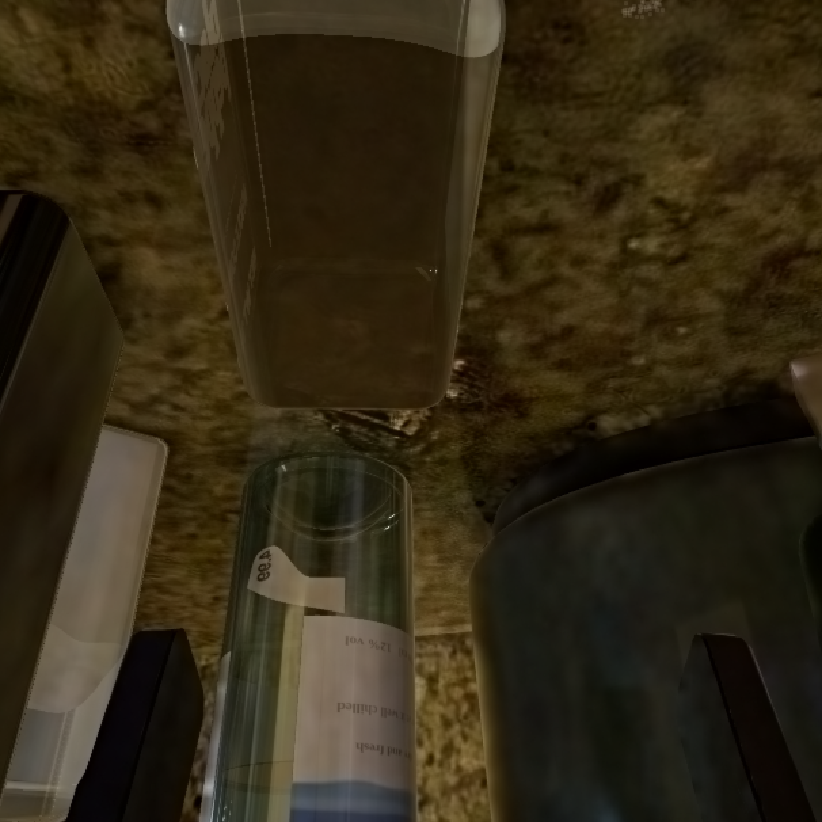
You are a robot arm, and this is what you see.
TCP to the spice shaker at (389, 144) along tool axis: 2.1 in.
the clear glass bottle at (286, 731) L/R of the jaws: Left.
TCP lateral offset to the spice shaker at (389, 144): 0.3 in left.
the clear glass bottle at (286, 731) distance to camera: 10.2 in.
gripper advance to level with point (818, 460): 4.6 in.
point (818, 460) side-to-side offset from the jaws: 5.1 in right.
